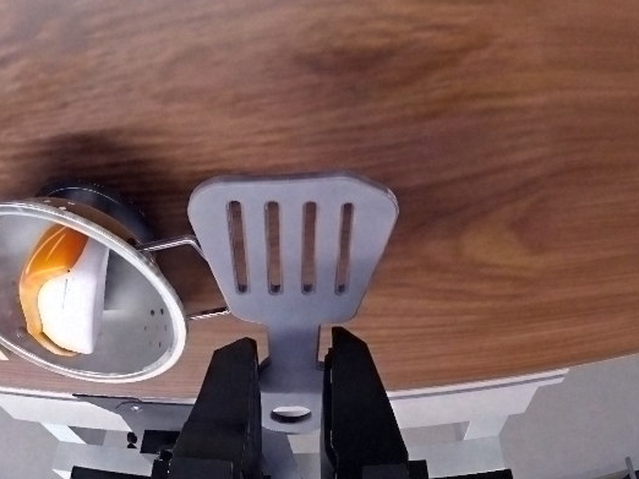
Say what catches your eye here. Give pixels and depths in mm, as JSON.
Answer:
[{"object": "silver colander", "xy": [92, 211], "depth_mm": 139}, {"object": "gray slotted spatula", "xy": [283, 384], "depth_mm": 126}]

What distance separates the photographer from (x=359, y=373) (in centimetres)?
10.5

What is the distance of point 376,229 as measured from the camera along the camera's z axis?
8.9 cm

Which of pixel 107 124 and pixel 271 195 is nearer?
pixel 271 195

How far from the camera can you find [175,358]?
0.547 ft

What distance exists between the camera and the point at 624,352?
0.248 metres

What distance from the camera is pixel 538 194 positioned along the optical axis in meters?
0.167

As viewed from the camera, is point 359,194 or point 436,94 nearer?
point 359,194

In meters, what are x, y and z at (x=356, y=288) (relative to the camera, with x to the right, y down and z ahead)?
(0.008, 0.010, 0.100)

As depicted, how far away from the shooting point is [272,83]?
139mm

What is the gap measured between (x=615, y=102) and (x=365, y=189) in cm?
11.8

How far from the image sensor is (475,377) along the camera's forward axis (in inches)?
10.02

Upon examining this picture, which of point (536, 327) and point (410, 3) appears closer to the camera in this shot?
point (410, 3)

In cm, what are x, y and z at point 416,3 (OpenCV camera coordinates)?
(2.8, -6.7, 12.1)

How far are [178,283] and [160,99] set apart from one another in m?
0.086

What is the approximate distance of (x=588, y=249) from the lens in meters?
0.188

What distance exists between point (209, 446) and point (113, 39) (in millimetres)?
116

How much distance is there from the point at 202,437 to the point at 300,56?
0.346 feet
